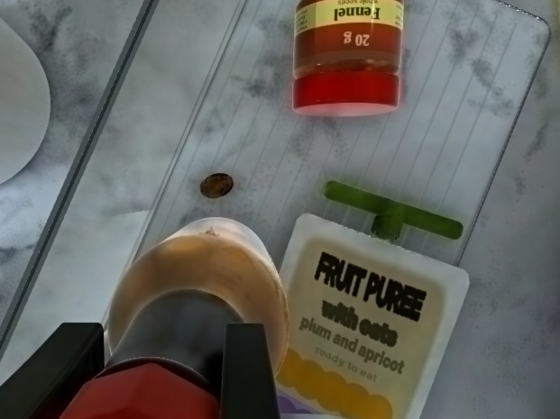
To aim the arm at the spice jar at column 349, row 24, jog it 2 inches to the right and 3 inches up.
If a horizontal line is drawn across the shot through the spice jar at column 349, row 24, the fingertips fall below it.
